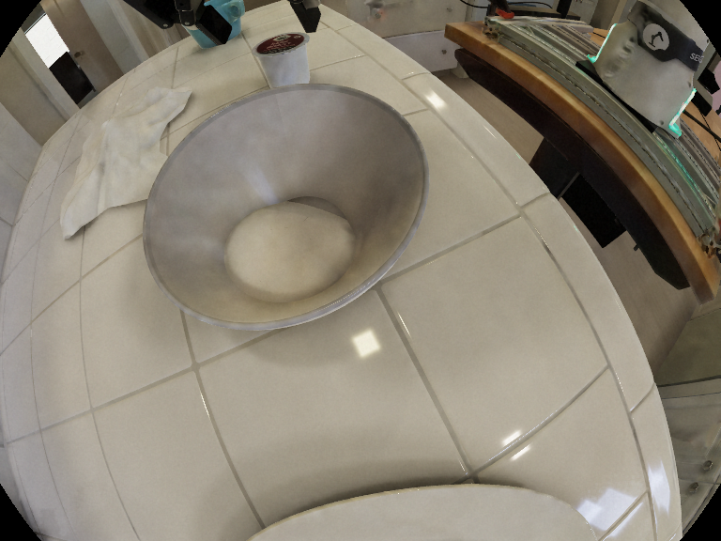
Which of point (166, 515) or the coffee pod at (288, 62) is the shorter distance from the camera? Answer in a sentence.
In this photo, of point (166, 515) and the coffee pod at (288, 62), the one closer to the camera is point (166, 515).

Give the depth of the crumpled white sheet at (112, 148) relative to the camera. Answer in a sentence.
The camera is separated from the crumpled white sheet at (112, 148) by 19.8 centimetres.

Which of the two, the grey bowl at (360, 158) or point (641, 151), is further from the camera? Answer in a sentence.
Between point (641, 151) and the grey bowl at (360, 158), the one that lies farther from the camera is point (641, 151).

is point (223, 469) more distant from the lens than point (447, 508)
yes

I need the actual distance from the grey bowl at (360, 158) to the coffee pod at (288, 62), not the on-screen one. Answer in a sentence.
The real-world distance between the grey bowl at (360, 158) and the coffee pod at (288, 62) is approximately 12.9 centimetres.

What's the distance from my viewpoint to point (84, 406)? Answer in a sentence.
Point (84, 406) has a depth from the camera of 12.5 centimetres.

Please give distance of the crumpled white sheet at (112, 148) from point (166, 515). Answer in a sentence.
Measured in 3D, the distance from the crumpled white sheet at (112, 148) to point (166, 515) is 31.9 centimetres.

